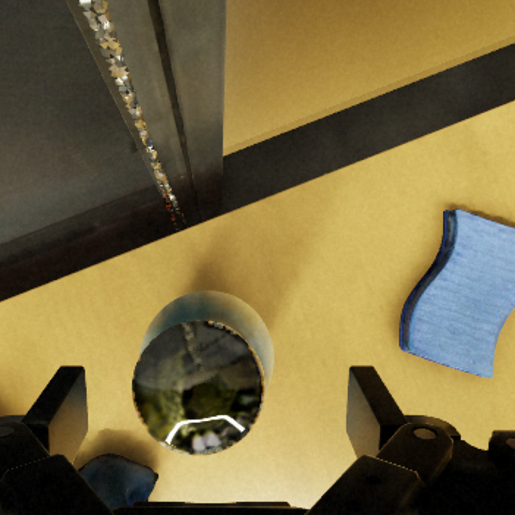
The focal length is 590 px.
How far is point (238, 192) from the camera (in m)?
1.16
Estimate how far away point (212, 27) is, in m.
0.26
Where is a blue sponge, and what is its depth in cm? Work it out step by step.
Location: (481, 297)
Opposite edges: (438, 363), (498, 223)
Apparent size = sqrt((498 - 438)^2 + (363 - 223)^2) = 152 px
Actual size ≈ 11.0 cm
Depth = focal length * actual size / apparent size = 590 * 11.0 / 152 = 42.7 cm
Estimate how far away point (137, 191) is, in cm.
49.4
